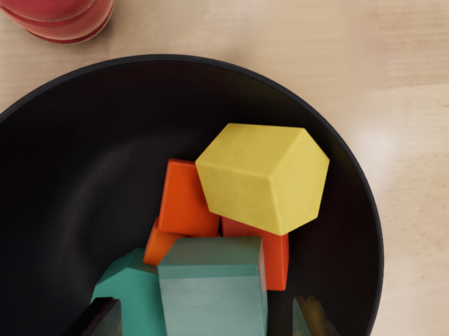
Robot, how far are your fingertips from pixel <56, 291> (metres)?
Approximately 0.096 m

How far forward of the tool tip is pixel <262, 242>, along the tool axis (metres)?
Approximately 0.030 m

Work out how far left or right pixel <174, 219> is from the claw. Measure in metres.
Left 0.017 m

left/right distance from the fingertips to pixel <262, 242>
Measure in metres.
Right 0.022 m

How far is it, along the gripper's heading, from the fingertips to pixel <174, 219> (metres)?
Approximately 0.035 m

Give the up/down error between the gripper's forward axis and pixel <174, 219>, measured in the wrist camera view. Measure in metres.
Up 0.025 m

